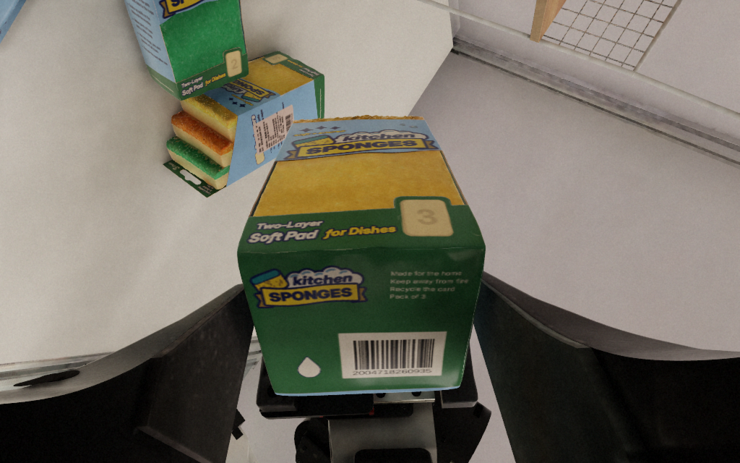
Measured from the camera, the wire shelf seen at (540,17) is 27 centimetres away.
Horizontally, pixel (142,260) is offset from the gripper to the left.
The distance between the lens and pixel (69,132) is 29 centimetres.
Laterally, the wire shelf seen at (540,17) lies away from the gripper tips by 14 centimetres to the right.
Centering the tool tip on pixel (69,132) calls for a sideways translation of 22 centimetres to the left.
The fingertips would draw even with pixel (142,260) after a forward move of 18 centimetres.
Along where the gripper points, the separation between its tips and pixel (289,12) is 36 centimetres.
